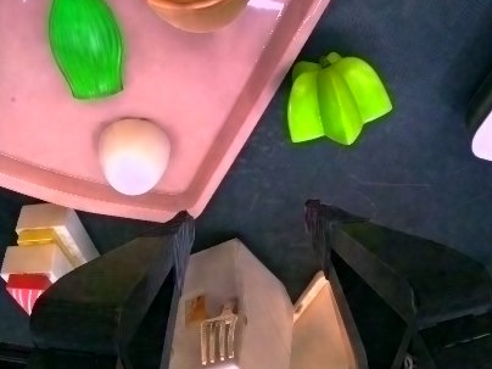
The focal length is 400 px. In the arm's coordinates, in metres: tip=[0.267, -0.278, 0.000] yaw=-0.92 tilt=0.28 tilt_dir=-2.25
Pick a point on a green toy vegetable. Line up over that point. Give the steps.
Green toy vegetable: pixel (93, 60)
Where the gripper would land: (230, 103)
Error right in the image ~ -0.060 m
Error up in the image ~ 0.038 m
Image right, in the arm's axes = (cos(yaw), sin(yaw)) = (cos(-0.92), sin(-0.92)) = (0.606, -0.796)
Image up, in the arm's axes = (-sin(yaw), cos(yaw)) = (0.796, 0.606)
Move = error right * image right + error up * image up = -0.060 * (0.606, -0.796) + 0.038 * (0.796, 0.606) = (-0.006, 0.071) m
New position = tip + move = (0.267, -0.278) + (-0.006, 0.071) = (0.261, -0.207) m
Length of the move = sqrt((-0.006)**2 + 0.071**2) = 0.071 m
Lined up before moving (within 0.02 m)? 0.071 >= 0.02, so no
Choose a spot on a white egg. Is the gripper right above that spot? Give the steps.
White egg: pixel (122, 145)
Where the gripper would land: (230, 103)
Error right in the image ~ -0.055 m
Error up in the image ~ -0.006 m
Image right, in the arm's axes = (cos(yaw), sin(yaw)) = (cos(-0.92), sin(-0.92)) = (0.606, -0.796)
Image up, in the arm's axes = (-sin(yaw), cos(yaw)) = (0.796, 0.606)
Move = error right * image right + error up * image up = -0.055 * (0.606, -0.796) + (-0.006) * (0.796, 0.606) = (-0.038, 0.040) m
New position = tip + move = (0.267, -0.278) + (-0.038, 0.040) = (0.229, -0.238) m
Length of the move = sqrt((-0.038)**2 + 0.040**2) = 0.055 m
Lined up (within 0.02 m)? 0.055 >= 0.02, so no
